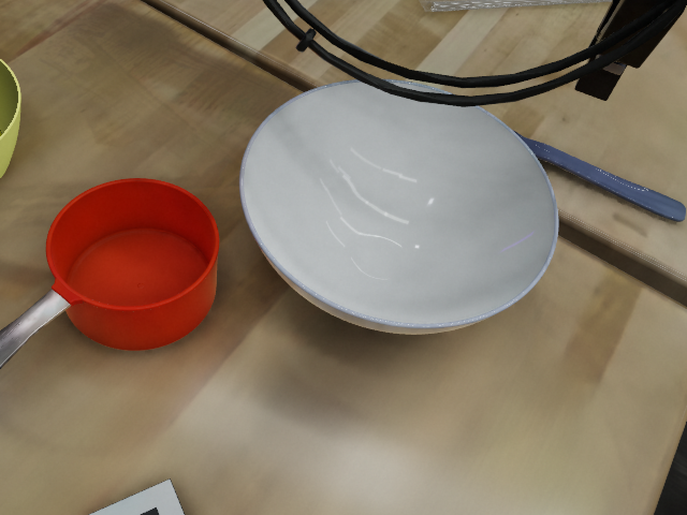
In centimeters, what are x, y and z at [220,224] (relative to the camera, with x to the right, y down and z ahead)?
(-7.7, -2.1, 46.4)

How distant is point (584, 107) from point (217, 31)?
0.295 m

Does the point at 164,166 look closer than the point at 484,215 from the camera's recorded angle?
No

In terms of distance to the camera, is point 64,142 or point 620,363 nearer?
point 620,363

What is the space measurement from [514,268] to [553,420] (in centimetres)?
9.0

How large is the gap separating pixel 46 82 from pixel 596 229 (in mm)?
395

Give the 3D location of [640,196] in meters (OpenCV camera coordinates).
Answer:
(0.213, -0.043, 0.528)

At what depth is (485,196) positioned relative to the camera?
1.478ft

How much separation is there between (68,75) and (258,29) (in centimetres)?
15.0

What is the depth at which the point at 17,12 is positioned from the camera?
54.9 cm

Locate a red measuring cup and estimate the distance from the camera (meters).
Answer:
[135, 264], 0.434 meters

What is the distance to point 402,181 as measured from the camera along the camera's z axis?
471 mm

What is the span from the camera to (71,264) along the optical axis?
16.63 inches

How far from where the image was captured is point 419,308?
42.0cm

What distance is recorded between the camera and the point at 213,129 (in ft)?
1.674

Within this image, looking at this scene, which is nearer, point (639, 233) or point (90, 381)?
point (90, 381)

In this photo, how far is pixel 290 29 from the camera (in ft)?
1.121

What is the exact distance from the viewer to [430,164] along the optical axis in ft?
1.531

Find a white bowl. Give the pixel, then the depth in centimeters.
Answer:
[397,216], 47.0 centimeters
